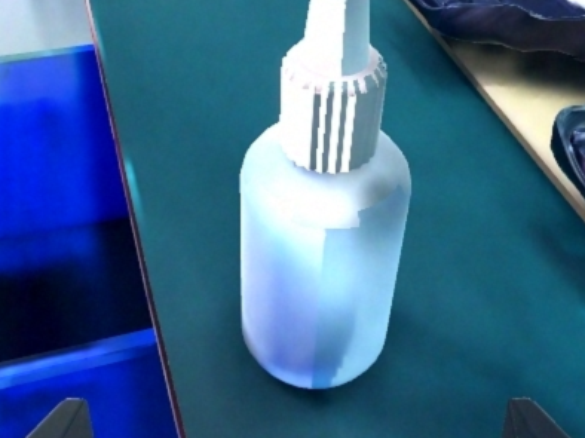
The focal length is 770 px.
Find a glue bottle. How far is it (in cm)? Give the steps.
Location: (340, 266)
Endpoints: (240, 250), (397, 264)
Span in pixels = √((397 − 240)² + (264 − 250)²) = 158 px
Physical span ≈ 3.1 cm
Distance from the camera = focal length × physical span ÷ span in pixels = 770 × 3.1 ÷ 158 = 15.1 cm
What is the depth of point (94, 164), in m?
1.02
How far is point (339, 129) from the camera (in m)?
0.13
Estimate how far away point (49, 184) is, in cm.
101.4
